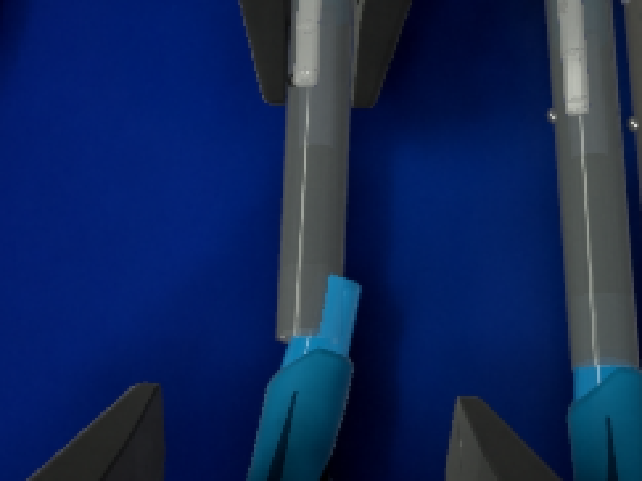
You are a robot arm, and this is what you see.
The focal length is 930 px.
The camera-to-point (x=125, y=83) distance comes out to 154 mm.
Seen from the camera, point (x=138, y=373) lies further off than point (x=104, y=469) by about 55 mm.
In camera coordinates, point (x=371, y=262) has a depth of 149 mm.
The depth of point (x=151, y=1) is 158 mm.
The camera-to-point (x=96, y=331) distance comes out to 144 mm.
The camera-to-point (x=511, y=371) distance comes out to 146 mm.
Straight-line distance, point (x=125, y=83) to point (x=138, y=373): 48 mm.
